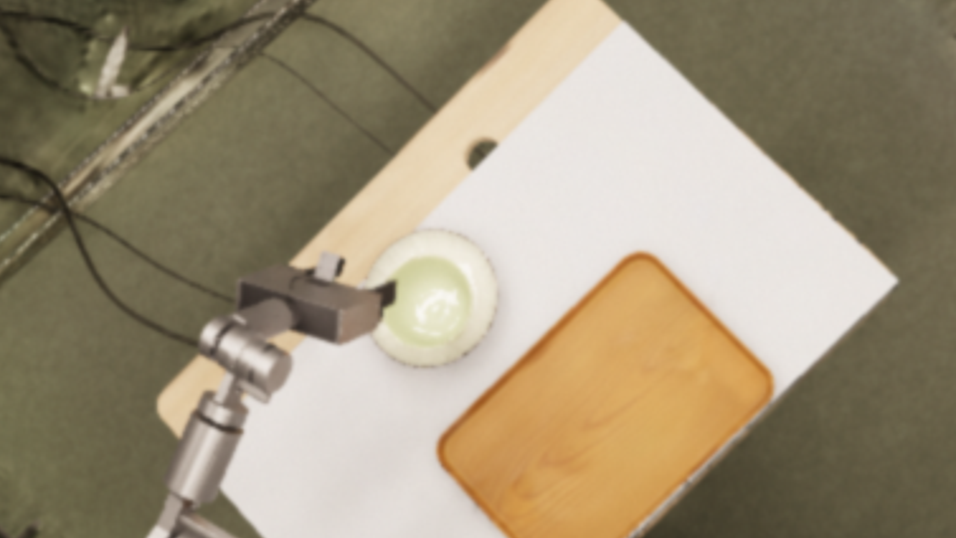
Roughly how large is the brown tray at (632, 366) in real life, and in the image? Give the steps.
Actual size ≈ 38.2 cm
Opposite edges: (494, 524), (714, 312)
Size in pixels = √((714 − 494)² + (524 − 312)²) = 306 px
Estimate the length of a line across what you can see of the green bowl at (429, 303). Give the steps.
Actual size ≈ 12.2 cm
Opposite edges: (428, 253), (428, 349)
Size in pixels = 349 − 253 = 96 px
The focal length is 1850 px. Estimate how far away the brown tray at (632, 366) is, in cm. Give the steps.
Distance = focal length × actual size ÷ size in pixels = 1850 × 38.2 ÷ 306 = 230.9 cm
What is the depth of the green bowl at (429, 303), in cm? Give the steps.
Distance = focal length × actual size ÷ size in pixels = 1850 × 12.2 ÷ 96 = 235.1 cm
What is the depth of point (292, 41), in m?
3.217
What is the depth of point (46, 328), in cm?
326.2
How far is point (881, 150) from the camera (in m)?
2.933
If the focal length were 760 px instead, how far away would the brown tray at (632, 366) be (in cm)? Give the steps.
Distance = focal length × actual size ÷ size in pixels = 760 × 38.2 ÷ 306 = 94.9 cm
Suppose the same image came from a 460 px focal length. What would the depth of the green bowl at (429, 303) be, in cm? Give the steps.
Distance = focal length × actual size ÷ size in pixels = 460 × 12.2 ÷ 96 = 58.5 cm
